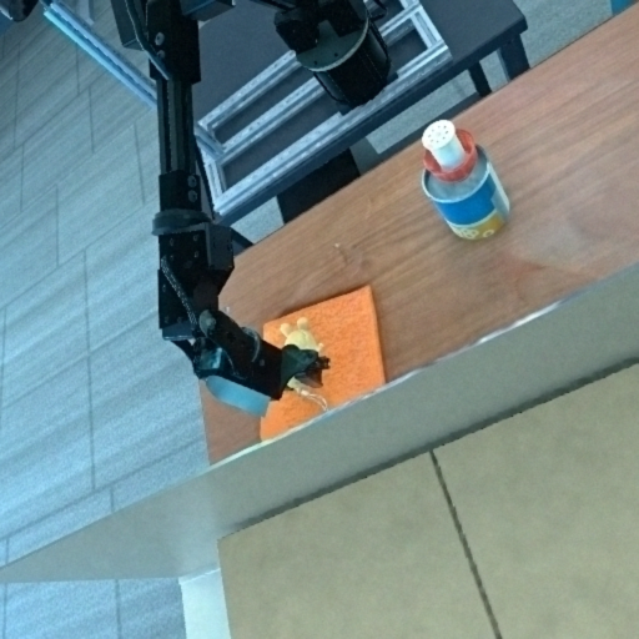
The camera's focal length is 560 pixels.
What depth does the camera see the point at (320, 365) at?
About 511 mm.

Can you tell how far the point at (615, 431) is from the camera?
About 427 mm.

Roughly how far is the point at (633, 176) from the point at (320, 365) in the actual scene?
About 334 mm.

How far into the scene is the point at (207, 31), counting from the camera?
About 1035 mm.

